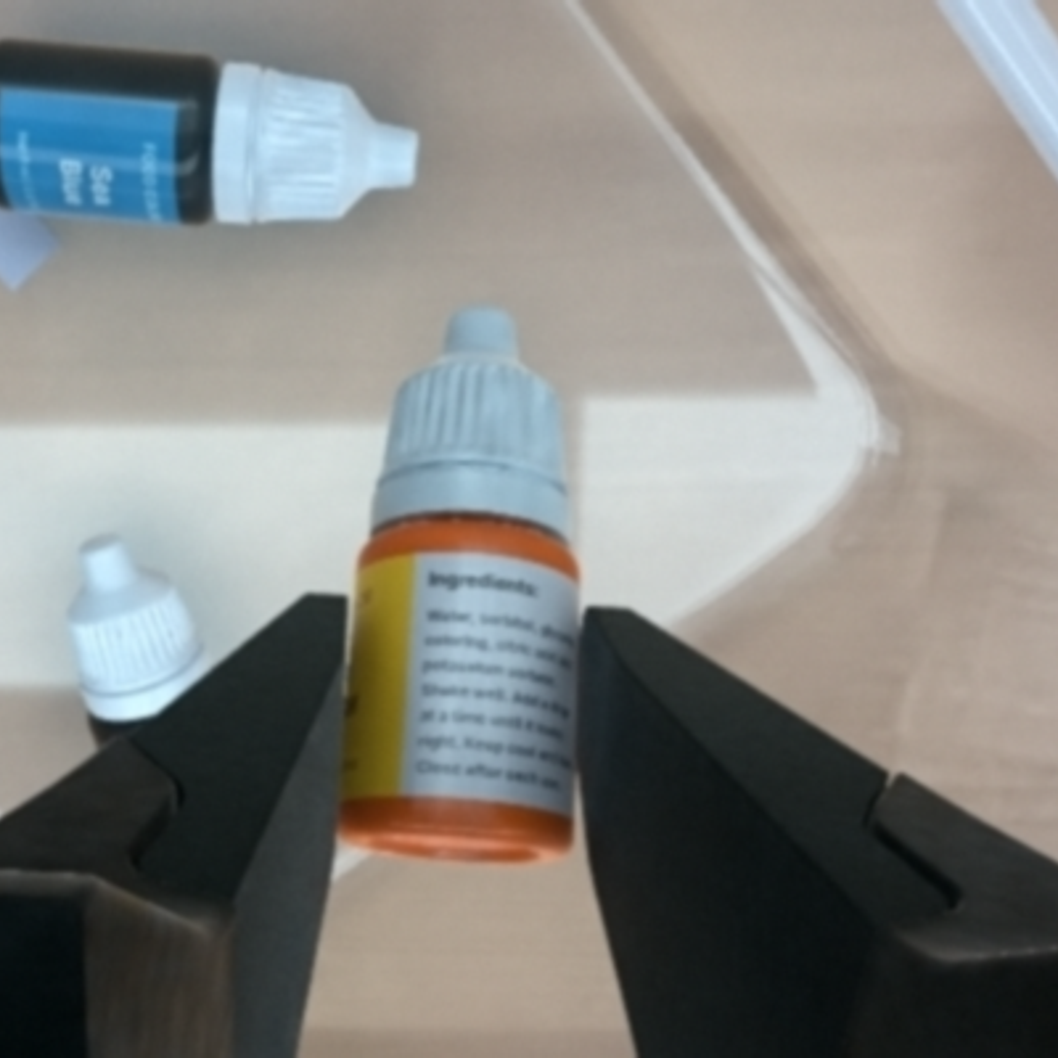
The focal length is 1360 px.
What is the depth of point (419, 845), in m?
0.112
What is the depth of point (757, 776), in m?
0.076
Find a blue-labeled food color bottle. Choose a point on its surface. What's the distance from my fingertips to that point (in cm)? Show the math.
Where the fingertips would meet: at (460, 663), depth: about 11.2 cm
Blue-labeled food color bottle: at (189, 125), depth: about 14.3 cm
Forward = object depth - fingertip depth = 14.3 - 11.2 = 3.1 cm
Right of the fingertips: about -2.6 cm
Down from the fingertips: about -5.3 cm
Distance = sqrt(forward^2 + right^2 + down^2) = sqrt(3.1^2 + (-2.6)^2 + (-5.3)^2) = 6.7 cm
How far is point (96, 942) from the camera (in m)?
0.037
